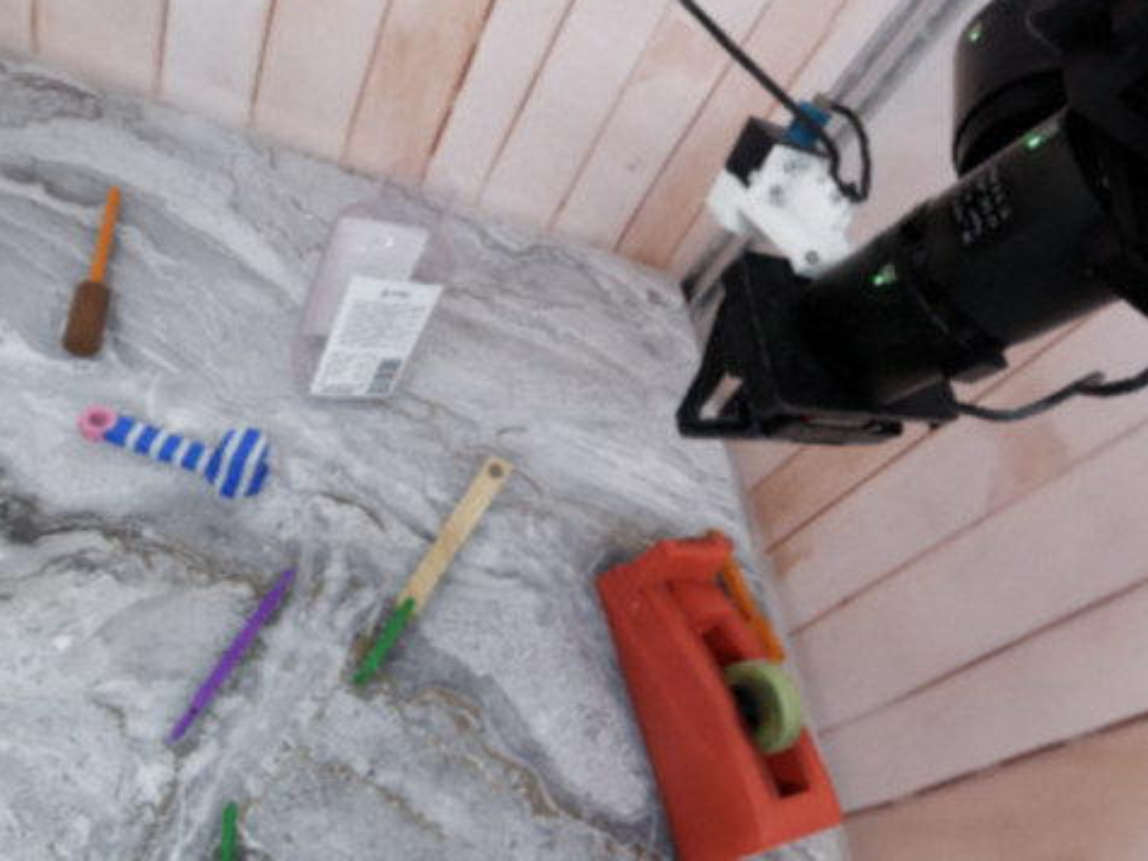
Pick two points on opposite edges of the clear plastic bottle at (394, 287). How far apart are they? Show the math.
Real size: about 6.5 cm
Edges: (318, 261), (441, 303)
Size in the image = sqrt((441 - 318)^2 + (303 - 261)^2) = 130 px
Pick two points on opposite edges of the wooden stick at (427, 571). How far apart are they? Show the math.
Real size: about 13.2 cm
Edges: (355, 682), (501, 461)
Size in the image = sqrt((501 - 355)^2 + (682 - 461)^2) = 265 px
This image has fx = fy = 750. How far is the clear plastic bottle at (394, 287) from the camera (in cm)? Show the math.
Distance = focal length * real size / size in the image = 750 * 6.5 / 130 = 37.5 cm
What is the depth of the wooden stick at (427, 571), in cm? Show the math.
Distance = focal length * real size / size in the image = 750 * 13.2 / 265 = 37.4 cm
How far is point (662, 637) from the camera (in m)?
0.385
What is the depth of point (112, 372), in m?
0.381
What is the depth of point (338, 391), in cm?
42.5
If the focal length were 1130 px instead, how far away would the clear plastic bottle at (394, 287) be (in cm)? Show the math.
Distance = focal length * real size / size in the image = 1130 * 6.5 / 130 = 56.5 cm
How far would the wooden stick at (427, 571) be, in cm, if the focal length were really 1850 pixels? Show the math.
Distance = focal length * real size / size in the image = 1850 * 13.2 / 265 = 92.2 cm
